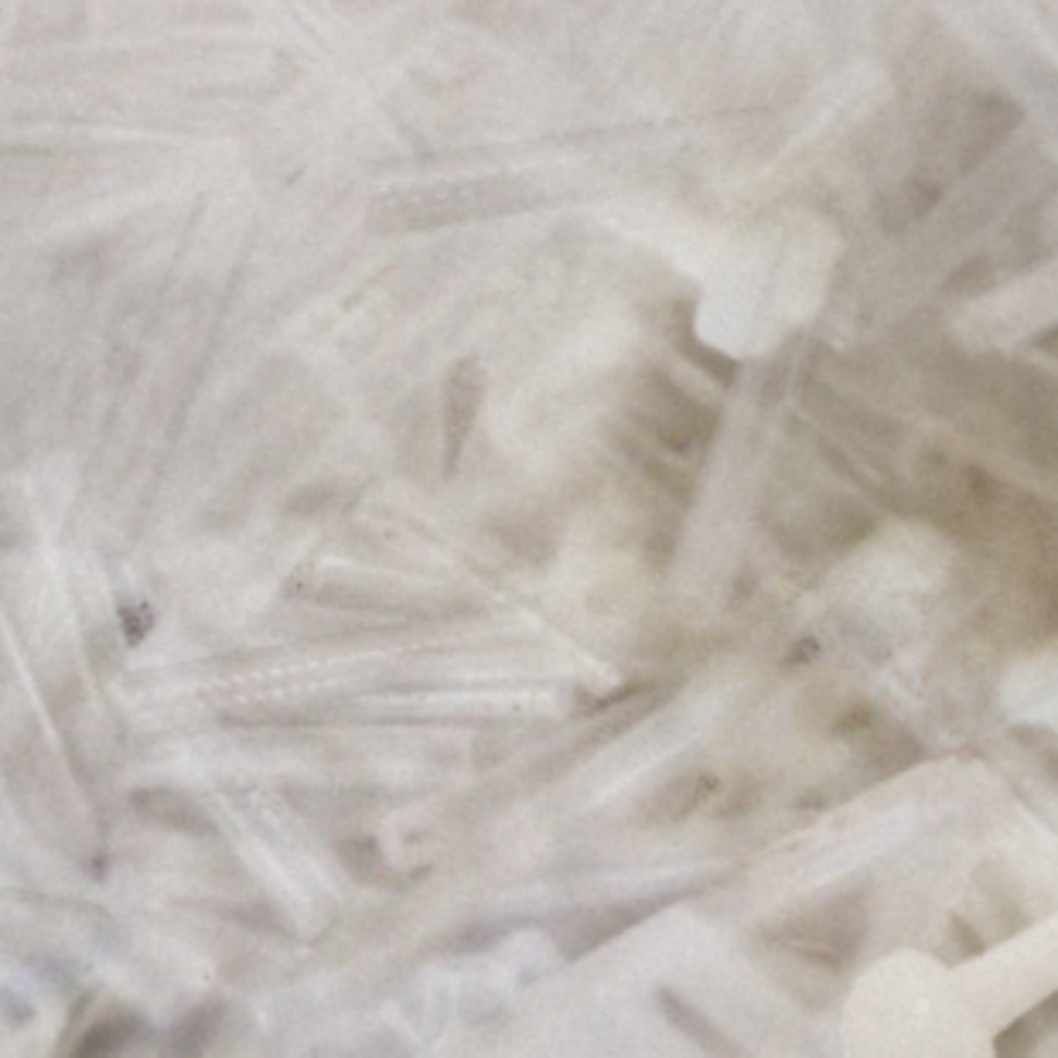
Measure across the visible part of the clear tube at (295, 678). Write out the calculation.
Real span ~ 4.1 cm
Opposite edges: (126, 711), (545, 630)
Span in the image = sqrt((545 - 126)**2 + (711 - 630)**2) = 427 px
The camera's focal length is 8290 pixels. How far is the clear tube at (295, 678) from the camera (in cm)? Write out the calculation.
Distance = focal length * real span / span in the image = 8290 * 4.1 / 427 = 79.6 cm
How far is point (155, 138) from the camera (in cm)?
84.0
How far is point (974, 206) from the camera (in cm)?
82.7
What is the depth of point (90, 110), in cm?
84.2
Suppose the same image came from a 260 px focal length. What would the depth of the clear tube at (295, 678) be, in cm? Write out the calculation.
Distance = focal length * real span / span in the image = 260 * 4.1 / 427 = 2.5 cm
